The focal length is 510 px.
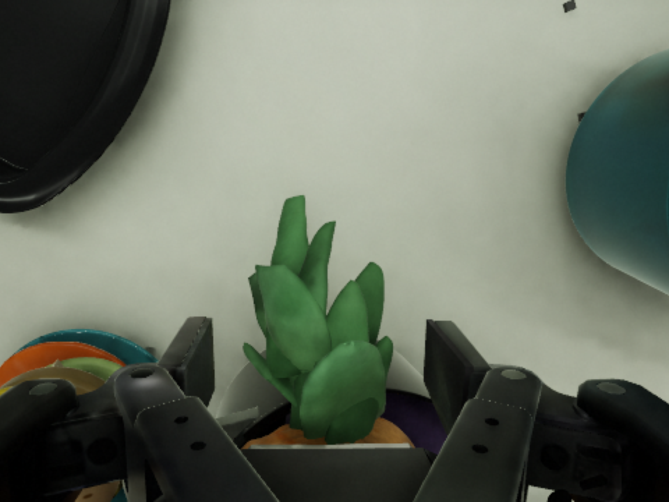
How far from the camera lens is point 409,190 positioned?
247 millimetres

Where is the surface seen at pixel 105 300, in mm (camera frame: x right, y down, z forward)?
(-115, 25, 250)

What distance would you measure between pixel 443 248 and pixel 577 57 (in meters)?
0.105

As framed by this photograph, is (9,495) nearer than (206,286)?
Yes

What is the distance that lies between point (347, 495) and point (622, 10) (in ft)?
0.816

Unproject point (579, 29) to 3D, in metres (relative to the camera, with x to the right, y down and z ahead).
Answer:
(0.109, -0.099, 0.237)

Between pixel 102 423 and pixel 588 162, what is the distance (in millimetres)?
208

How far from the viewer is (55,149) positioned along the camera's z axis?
204mm

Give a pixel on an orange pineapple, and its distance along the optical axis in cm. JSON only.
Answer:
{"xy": [340, 364], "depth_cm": 13.5}

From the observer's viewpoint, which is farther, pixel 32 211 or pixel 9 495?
pixel 32 211

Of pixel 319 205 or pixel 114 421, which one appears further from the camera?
pixel 319 205

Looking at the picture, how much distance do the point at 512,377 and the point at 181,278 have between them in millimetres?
179

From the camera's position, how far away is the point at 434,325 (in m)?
0.153

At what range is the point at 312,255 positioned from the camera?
15.9 cm

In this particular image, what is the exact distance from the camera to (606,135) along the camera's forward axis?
0.211 meters

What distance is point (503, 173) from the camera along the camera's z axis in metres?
0.248

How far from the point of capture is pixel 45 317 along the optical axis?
25.0 cm

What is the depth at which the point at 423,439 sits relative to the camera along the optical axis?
7.50 inches
